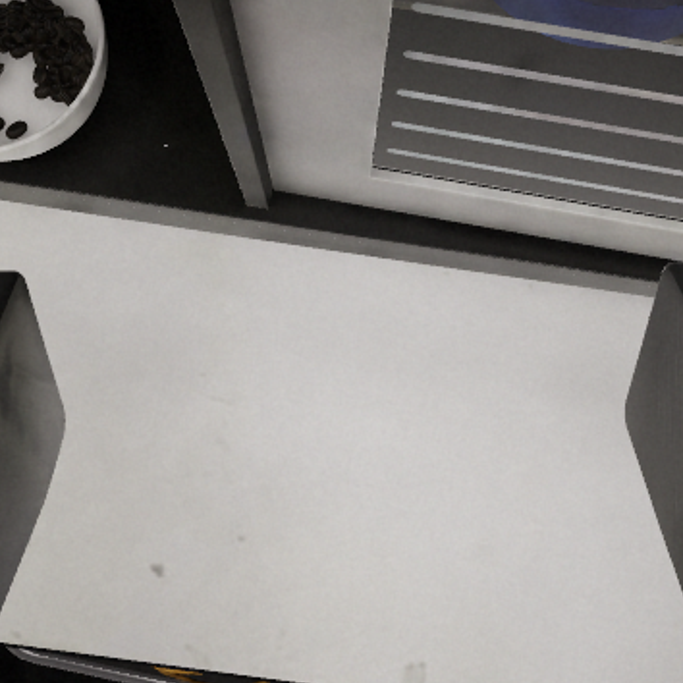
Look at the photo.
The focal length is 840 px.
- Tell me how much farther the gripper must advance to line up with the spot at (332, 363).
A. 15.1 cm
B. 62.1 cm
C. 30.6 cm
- C. 30.6 cm
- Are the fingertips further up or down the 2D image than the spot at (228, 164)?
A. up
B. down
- B. down
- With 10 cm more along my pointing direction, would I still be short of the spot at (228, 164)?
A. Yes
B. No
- A. Yes
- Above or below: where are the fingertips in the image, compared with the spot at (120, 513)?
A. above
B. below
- A. above
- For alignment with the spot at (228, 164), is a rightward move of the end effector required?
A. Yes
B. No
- B. No
